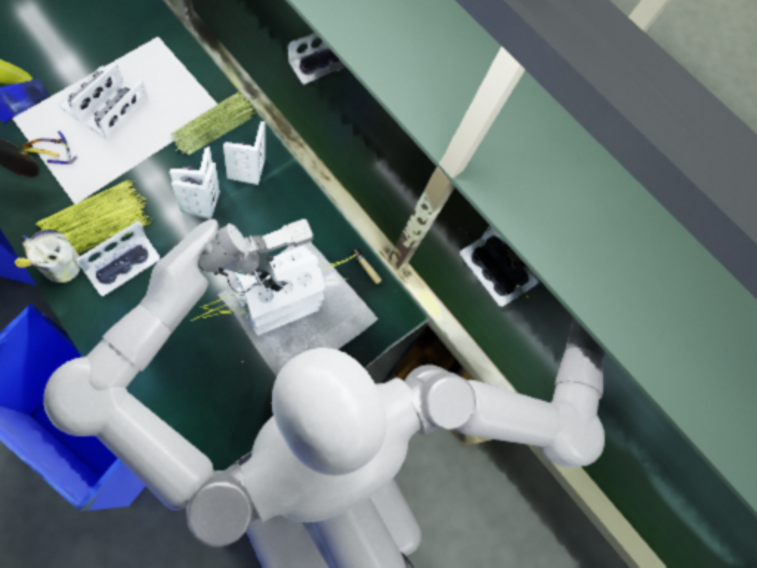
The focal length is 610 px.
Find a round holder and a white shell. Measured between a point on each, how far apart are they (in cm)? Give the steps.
Round holder: pixel (43, 250), depth ≈ 149.3 cm
White shell: pixel (87, 93), depth ≈ 170.1 cm
Difference across the image ≈ 44.3 cm
Depth difference = 170.1 − 149.3 = 20.8 cm
Straight-line distance = √(difference across the image² + depth difference²) = √(44.3² + 20.8²) = 48.9 cm
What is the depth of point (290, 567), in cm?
180.5
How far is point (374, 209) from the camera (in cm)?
170.5
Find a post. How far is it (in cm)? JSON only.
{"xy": [410, 243], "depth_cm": 145.7}
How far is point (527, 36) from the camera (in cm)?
47.7
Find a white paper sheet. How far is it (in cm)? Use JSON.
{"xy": [172, 96], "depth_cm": 179.5}
